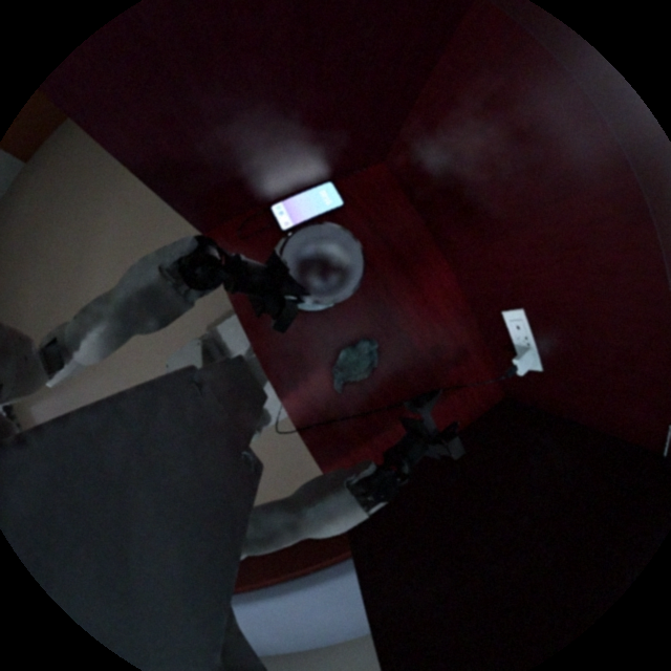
How much distance separates the camera from the cloth at pixel (353,369) (cm)? No need to be exact. Answer in JSON. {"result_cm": 62}
How much distance separates the camera from the phone at pixel (327,199) (cm)? No need to be exact. Answer in JSON. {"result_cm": 60}
How much distance separates the camera from the spot at (146,452) (cm)? No need to be exact. Answer in JSON. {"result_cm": 16}
How much distance separates the camera from the spot at (261,525) (cm)? No need to be exact. Answer in JSON. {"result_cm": 39}
How much distance separates the camera from the spot at (305,217) (cm)? No need to be exact. Answer in JSON. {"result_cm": 59}
How much distance separates the camera from the white wall socket at pixel (525,337) (cm)? No need to be exact. Answer in JSON. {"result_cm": 49}
How far does the camera sit from the spot at (83,319) (cm)? No need to be exact. Answer in JSON. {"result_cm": 30}
